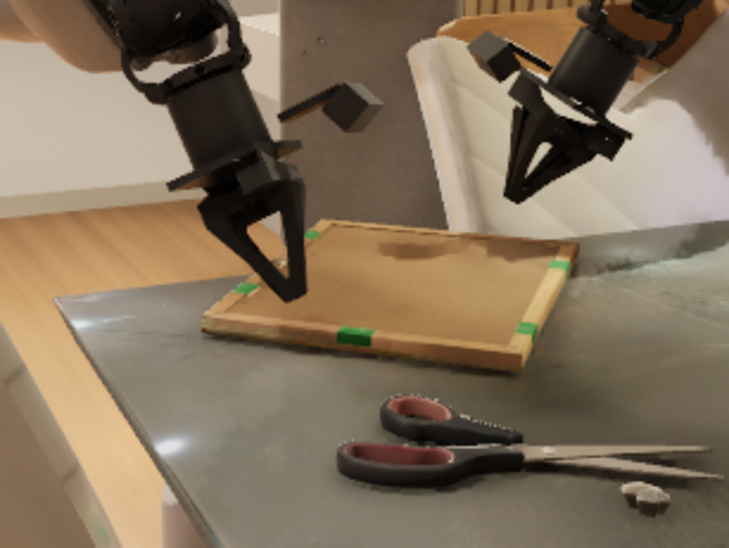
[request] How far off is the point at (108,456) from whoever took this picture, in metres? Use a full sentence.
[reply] The camera is separated from the point at (108,456) by 2.564 meters.
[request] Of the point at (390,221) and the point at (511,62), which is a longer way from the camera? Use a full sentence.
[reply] Of the pair the point at (390,221) and the point at (511,62), the one farther out is the point at (390,221).
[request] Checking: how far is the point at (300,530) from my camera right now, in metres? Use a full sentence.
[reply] The scene depth at the point at (300,530) is 0.664 meters.
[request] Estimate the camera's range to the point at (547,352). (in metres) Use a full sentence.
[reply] The photo places the point at (547,352) at a depth of 0.910 meters.
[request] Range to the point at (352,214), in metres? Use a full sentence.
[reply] By my estimate, the point at (352,214) is 1.370 meters from the camera.
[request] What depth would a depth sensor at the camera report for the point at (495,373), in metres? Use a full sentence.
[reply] The camera is separated from the point at (495,373) by 0.871 meters.
